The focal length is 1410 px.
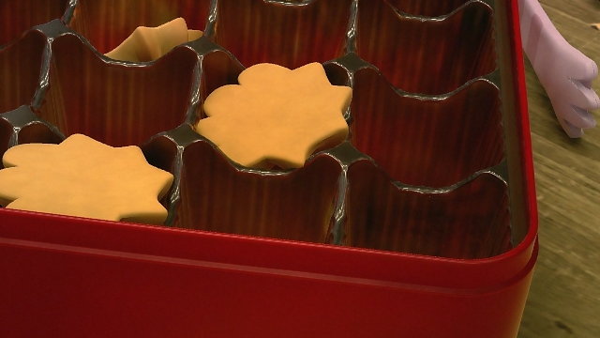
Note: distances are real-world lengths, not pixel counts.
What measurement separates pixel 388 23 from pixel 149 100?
0.270ft

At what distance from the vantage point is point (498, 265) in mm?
331

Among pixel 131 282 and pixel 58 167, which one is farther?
pixel 58 167

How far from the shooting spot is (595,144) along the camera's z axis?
18.72 inches

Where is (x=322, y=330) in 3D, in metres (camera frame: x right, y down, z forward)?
(0.005, 0.039, 0.342)

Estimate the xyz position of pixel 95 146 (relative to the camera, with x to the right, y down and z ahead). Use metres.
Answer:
(-0.054, -0.006, 0.370)

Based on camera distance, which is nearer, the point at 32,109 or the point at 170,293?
the point at 170,293

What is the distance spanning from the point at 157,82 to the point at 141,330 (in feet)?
0.303

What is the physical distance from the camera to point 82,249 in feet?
1.090

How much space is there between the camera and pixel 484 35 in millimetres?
439

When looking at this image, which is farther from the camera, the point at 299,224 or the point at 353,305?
the point at 299,224

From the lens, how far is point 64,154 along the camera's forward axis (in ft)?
1.196

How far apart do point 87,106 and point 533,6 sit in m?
0.172

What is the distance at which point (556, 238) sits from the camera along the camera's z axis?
0.435m

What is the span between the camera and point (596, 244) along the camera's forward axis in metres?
0.435

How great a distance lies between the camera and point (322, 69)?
1.312 feet

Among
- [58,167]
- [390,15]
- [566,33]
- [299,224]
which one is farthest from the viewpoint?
[566,33]

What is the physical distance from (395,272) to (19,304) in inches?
3.63

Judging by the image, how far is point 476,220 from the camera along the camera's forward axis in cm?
37.9

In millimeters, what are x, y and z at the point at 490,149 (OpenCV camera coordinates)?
(53, -5, 394)

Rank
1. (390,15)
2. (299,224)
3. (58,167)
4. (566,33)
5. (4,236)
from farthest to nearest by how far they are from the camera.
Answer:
1. (566,33)
2. (390,15)
3. (299,224)
4. (58,167)
5. (4,236)

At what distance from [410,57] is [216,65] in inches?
2.94

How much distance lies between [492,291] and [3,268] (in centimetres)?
11.7
